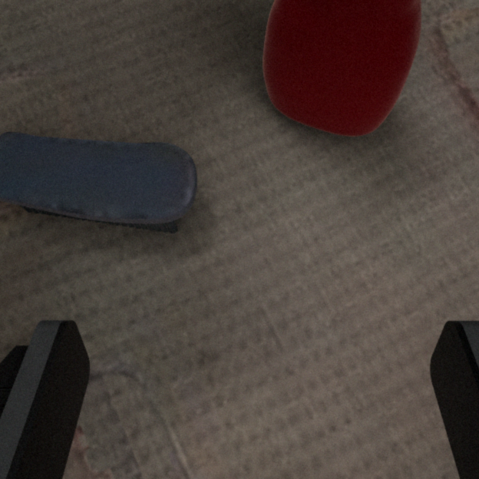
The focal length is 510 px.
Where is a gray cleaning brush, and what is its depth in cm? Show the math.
Location: (40, 176)
Edges: (23, 208), (32, 135)
Size in the image = √((32 - 23)² + (208 - 135)²) = 74 px
Actual size ≈ 3.8 cm
Distance = focal length × actual size / size in the image = 510 × 3.8 / 74 = 26.2 cm
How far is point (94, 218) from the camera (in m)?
0.25
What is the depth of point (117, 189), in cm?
25.1
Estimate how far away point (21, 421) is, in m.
0.10
